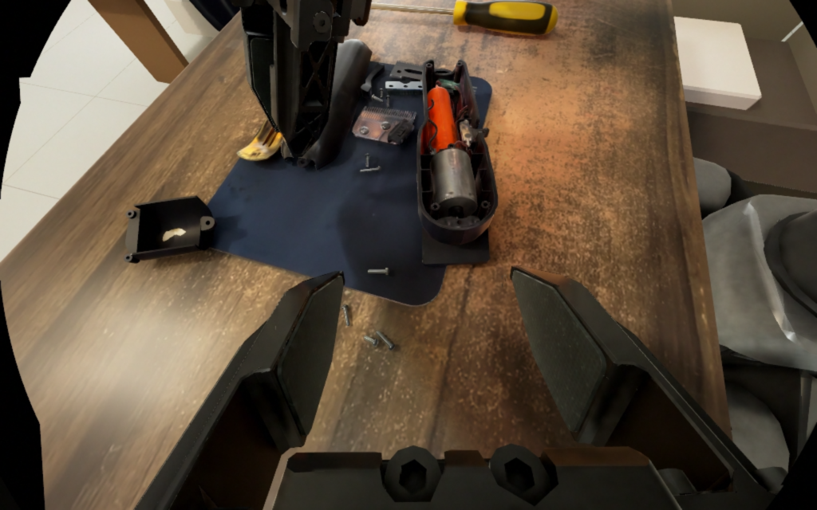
How far does the hand have to reach forward to get level with the silver toothed blade at pixel (376, 117)? Answer in a sentence.
Answer: The forward distance from the fingertips along the gripper's axis to the silver toothed blade at pixel (376, 117) is 178 mm.
Distance between end-effector fingertips and the black motor cover at pixel (169, 216)? Answer in a sentence.
Answer: From the end effector fingertips to the black motor cover at pixel (169, 216) it is 201 mm.
Distance between end-effector fingertips and the spot at (722, 275)? Answer in a sentence.
Answer: The spot at (722, 275) sits 266 mm from the gripper's fingertips.
Is it a move to the right to line the TCP up with the black housing at pixel (452, 221)?
Answer: yes
What's the move from fingertips to the grey cutter blade at pixel (413, 68), per gripper axis? Answer in a sentence.
Answer: In gripper coordinates, the offset from the fingertips to the grey cutter blade at pixel (413, 68) is 3 mm left, 75 mm up and 229 mm forward.
